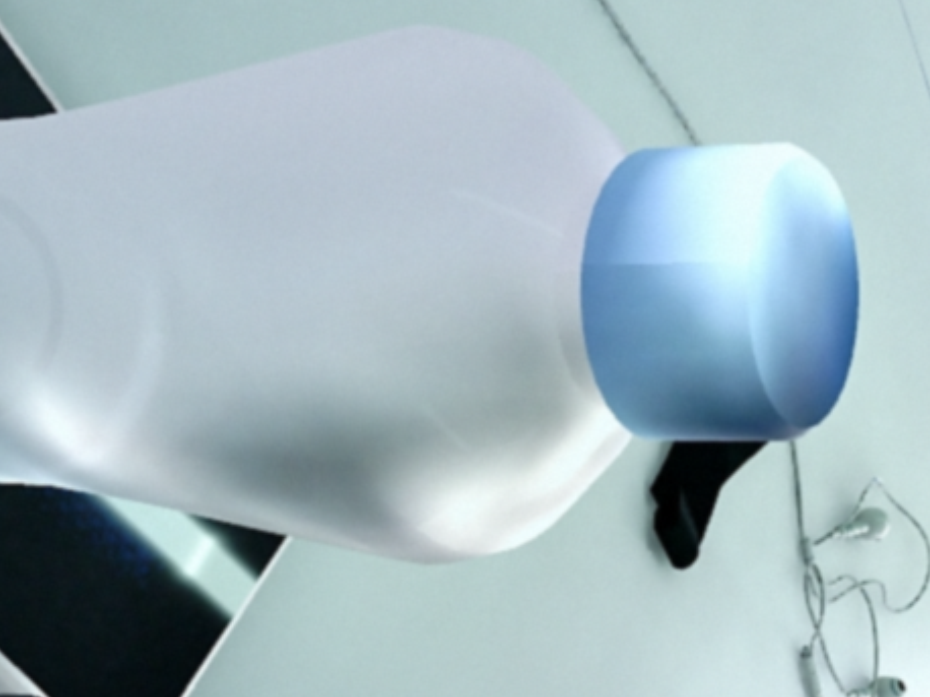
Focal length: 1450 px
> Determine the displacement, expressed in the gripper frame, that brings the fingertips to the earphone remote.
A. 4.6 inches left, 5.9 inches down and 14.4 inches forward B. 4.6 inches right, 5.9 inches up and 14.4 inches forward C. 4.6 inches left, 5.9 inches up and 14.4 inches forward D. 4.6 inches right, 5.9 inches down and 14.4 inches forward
D
